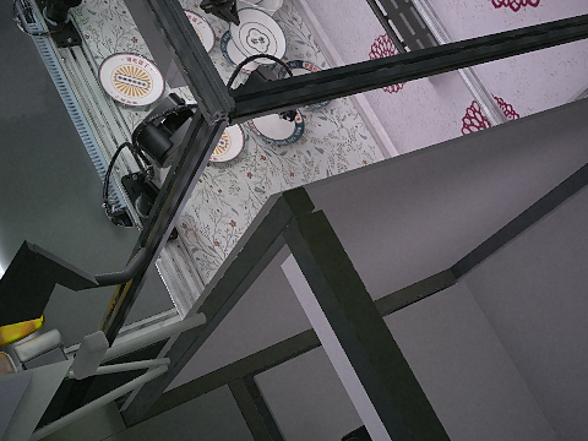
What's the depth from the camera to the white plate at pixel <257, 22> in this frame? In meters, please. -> about 2.11 m
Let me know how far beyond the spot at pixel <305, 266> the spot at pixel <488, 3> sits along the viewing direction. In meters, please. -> about 1.01 m
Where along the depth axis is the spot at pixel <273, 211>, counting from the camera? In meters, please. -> about 0.85 m
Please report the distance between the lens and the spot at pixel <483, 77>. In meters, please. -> about 1.91 m
